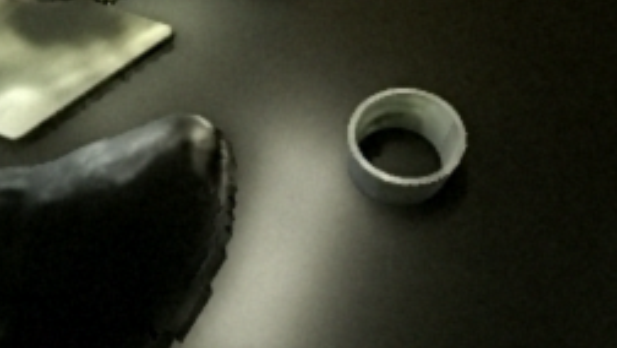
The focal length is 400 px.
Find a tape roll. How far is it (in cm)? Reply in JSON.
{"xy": [429, 116], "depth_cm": 33.8}
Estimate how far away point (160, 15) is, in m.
0.424
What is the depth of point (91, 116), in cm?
38.7
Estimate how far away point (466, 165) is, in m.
0.358
